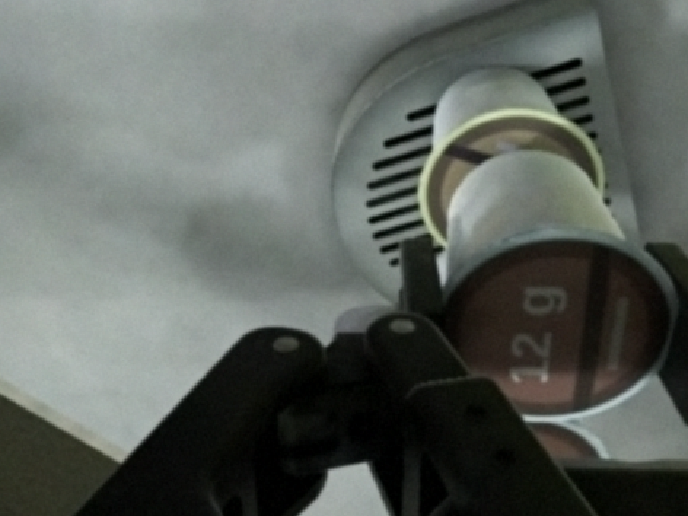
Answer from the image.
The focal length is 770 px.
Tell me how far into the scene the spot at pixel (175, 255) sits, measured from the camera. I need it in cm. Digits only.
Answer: 31.4
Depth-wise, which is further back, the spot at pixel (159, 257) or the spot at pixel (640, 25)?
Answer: spot at pixel (159, 257)
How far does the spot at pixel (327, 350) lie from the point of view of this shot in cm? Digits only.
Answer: 12.9
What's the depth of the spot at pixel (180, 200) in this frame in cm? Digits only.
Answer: 29.9
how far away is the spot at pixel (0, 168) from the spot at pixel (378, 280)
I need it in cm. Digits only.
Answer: 14.9
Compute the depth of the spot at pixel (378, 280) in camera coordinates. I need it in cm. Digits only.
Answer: 27.7
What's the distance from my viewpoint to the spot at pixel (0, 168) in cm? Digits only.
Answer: 29.5
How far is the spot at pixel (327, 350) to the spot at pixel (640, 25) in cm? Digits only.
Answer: 18.3
